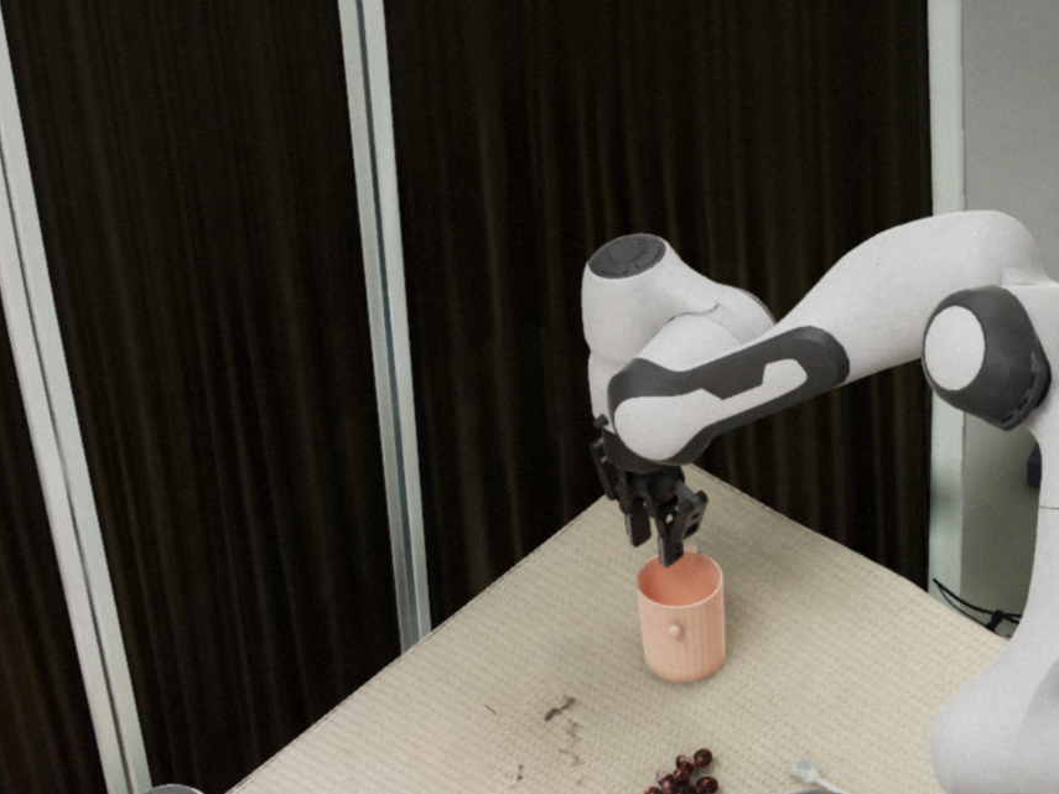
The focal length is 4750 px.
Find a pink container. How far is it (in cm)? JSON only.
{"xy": [691, 638], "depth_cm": 435.3}
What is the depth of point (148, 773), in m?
4.403
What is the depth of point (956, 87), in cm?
474.3
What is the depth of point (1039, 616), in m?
3.753
